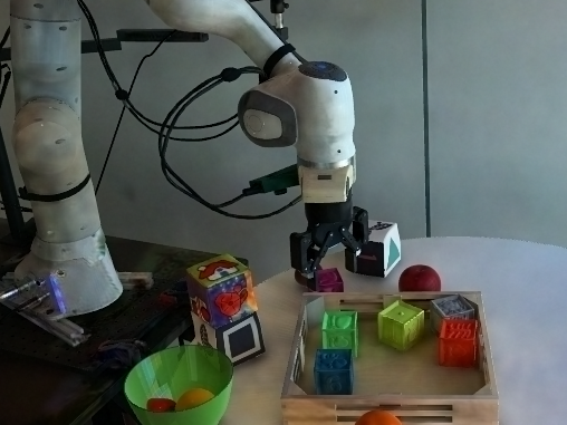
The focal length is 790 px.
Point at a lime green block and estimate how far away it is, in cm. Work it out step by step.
Position in the image: (400, 331)
Opposite edges: (392, 346), (409, 304)
Size in the image = √((409 - 392)² + (346 - 304)²) = 45 px
Real size ≈ 7.3 cm
Depth = focal length · real size / size in the image = 790 · 7.3 / 45 = 128.2 cm
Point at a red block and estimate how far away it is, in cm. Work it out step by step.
Position in the image: (462, 341)
Opposite edges: (457, 319), (457, 366)
Size in the image = 366 - 319 = 47 px
Real size ≈ 7.3 cm
Depth = focal length · real size / size in the image = 790 · 7.3 / 47 = 122.7 cm
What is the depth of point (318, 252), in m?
1.219
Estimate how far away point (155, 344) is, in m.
1.403
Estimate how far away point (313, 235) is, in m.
1.208
